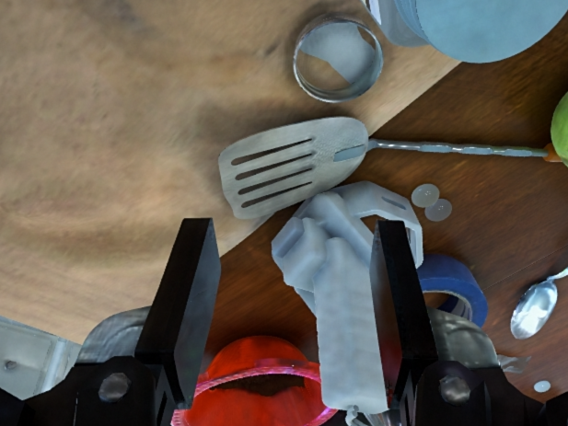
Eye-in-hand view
The gap between the jaw tips and the spatula near column 328, row 166 is about 0.138 meters.
Between the glass bead near column 426, row 197 and the metal spoon near column 531, row 300, my fingertips are closest to the glass bead.
Relative to my fingers, the surface at column 330, row 67 is on my right.
The surface at column 110, row 294 sits 0.246 meters from the gripper's fingertips.
